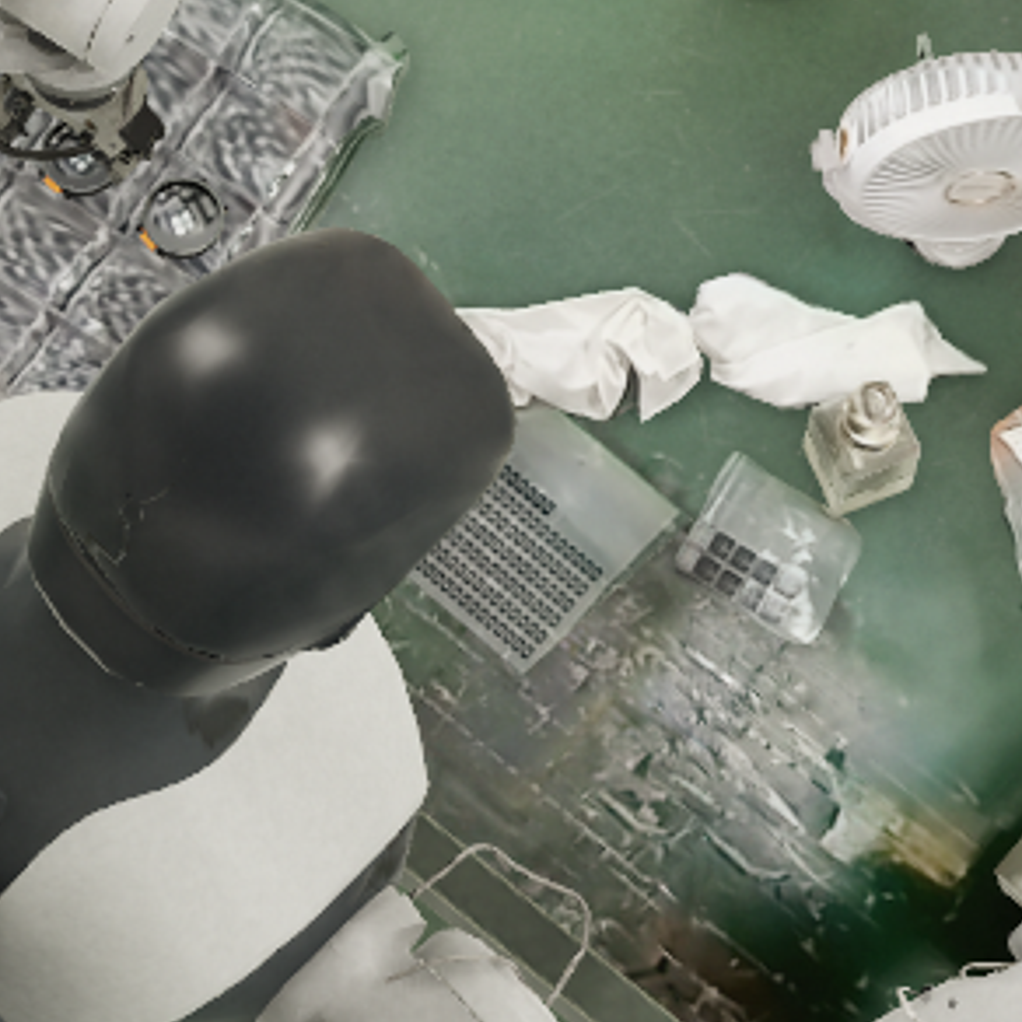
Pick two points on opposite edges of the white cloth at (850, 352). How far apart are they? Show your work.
Real size ≈ 16.7 cm
Endpoints: (693, 329), (982, 372)
Apparent size = sqrt((982 - 693)^2 + (372 - 329)^2) = 292 px
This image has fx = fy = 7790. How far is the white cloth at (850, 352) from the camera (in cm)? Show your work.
Distance = focal length * real size / apparent size = 7790 * 16.7 / 292 = 445.5 cm
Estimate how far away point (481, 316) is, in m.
4.418
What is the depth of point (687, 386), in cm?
440.5
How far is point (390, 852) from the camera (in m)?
3.764
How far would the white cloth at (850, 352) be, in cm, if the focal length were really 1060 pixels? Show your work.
Distance = focal length * real size / apparent size = 1060 * 16.7 / 292 = 60.6 cm
